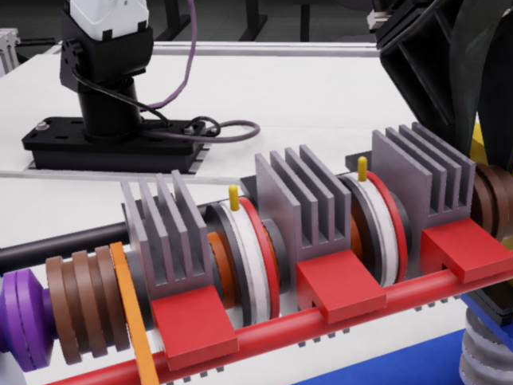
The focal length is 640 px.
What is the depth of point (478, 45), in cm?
27.9
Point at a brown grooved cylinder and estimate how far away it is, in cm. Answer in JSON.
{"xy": [82, 287], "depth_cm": 25.6}
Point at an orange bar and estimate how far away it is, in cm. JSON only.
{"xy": [142, 350], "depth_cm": 21.4}
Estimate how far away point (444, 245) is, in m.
0.284
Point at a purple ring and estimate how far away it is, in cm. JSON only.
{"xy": [41, 301], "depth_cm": 26.0}
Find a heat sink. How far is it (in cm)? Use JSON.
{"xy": [167, 252], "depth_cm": 24.9}
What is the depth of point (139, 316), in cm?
22.9
